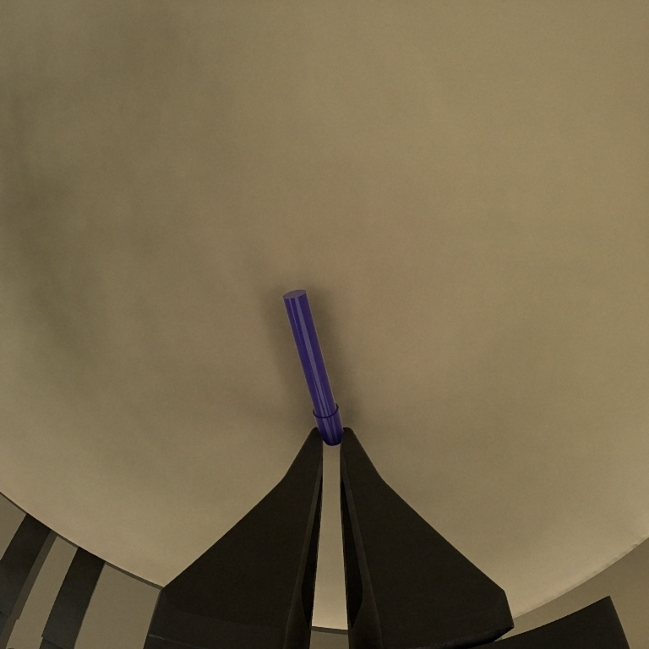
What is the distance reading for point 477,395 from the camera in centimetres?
10.6

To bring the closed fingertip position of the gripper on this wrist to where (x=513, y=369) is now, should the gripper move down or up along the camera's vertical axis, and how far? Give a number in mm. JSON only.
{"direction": "up", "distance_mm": 23}

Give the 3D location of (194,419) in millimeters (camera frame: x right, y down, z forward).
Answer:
(-48, 35, 112)

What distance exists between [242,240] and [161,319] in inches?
1.45

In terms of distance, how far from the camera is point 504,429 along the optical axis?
0.375ft

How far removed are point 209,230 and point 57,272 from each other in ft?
0.202

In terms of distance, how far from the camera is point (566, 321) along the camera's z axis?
92 millimetres

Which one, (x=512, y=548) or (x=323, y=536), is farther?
(x=512, y=548)

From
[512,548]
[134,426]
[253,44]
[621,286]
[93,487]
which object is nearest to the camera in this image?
[253,44]

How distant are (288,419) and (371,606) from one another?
7.7 cm

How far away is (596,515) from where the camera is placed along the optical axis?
0.551 feet

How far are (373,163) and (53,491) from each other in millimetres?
270

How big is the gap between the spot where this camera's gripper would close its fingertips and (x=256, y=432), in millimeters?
28

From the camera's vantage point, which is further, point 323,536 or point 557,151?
point 323,536

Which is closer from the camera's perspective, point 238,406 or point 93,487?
point 238,406

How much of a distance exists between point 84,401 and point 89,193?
0.087 m

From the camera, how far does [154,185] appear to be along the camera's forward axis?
0.247 ft

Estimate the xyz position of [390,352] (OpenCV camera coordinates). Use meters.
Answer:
(0.020, 0.009, 0.098)

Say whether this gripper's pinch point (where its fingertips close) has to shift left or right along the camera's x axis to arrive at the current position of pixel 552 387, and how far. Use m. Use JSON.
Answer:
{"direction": "right", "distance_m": 0.086}

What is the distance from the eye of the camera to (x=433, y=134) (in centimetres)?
7.0

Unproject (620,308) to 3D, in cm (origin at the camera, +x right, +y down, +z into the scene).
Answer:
(11.2, -0.6, 8.9)

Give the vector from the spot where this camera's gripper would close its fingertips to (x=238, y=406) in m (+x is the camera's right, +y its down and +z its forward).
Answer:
(-0.032, -0.011, 0.002)

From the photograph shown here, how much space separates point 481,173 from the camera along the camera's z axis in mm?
73

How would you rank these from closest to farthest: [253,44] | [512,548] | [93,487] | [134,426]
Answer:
1. [253,44]
2. [134,426]
3. [93,487]
4. [512,548]

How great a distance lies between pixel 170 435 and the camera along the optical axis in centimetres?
11.7

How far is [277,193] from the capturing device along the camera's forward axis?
3.04 inches

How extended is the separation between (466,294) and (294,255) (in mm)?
50
